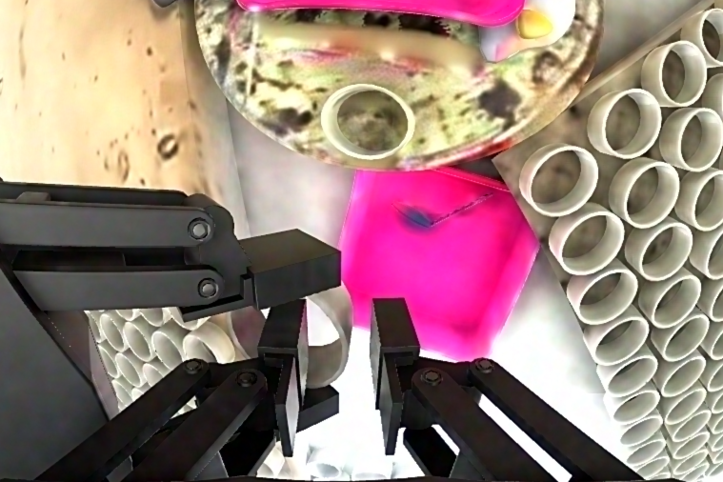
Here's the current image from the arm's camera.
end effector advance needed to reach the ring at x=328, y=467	13 cm
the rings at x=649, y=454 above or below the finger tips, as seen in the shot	below
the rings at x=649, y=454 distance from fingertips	28 cm
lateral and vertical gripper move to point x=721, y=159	right 20 cm, then up 4 cm
